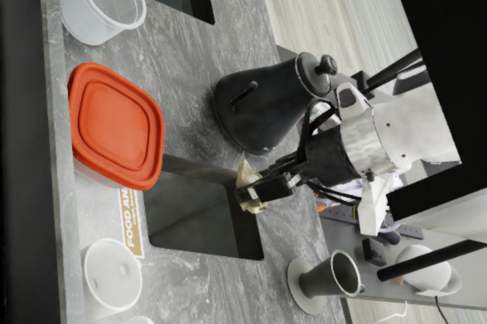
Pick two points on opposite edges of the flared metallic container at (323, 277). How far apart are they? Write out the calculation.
Real size ~ 11.1 cm
Edge pixels: (290, 293), (354, 263)
Size in pixels = sqrt((354 - 290)**2 + (293 - 263)**2) = 71 px
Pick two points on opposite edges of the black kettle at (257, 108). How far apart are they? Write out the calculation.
Real size ~ 15.1 cm
Edge pixels: (222, 127), (304, 84)
Size in pixels = sqrt((304 - 222)**2 + (127 - 84)**2) = 93 px
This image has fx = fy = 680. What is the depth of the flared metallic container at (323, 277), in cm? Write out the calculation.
Distance = focal length * real size / size in pixels = 680 * 11.1 / 71 = 106.3 cm
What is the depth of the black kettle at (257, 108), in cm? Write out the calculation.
Distance = focal length * real size / size in pixels = 680 * 15.1 / 93 = 110.4 cm
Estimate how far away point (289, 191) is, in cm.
88.9
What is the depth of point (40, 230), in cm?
70.4
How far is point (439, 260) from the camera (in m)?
1.39
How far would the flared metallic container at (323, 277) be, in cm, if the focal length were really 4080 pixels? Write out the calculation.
Distance = focal length * real size / size in pixels = 4080 * 11.1 / 71 = 637.9 cm
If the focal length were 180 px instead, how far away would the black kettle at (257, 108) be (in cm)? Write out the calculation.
Distance = focal length * real size / size in pixels = 180 * 15.1 / 93 = 29.2 cm
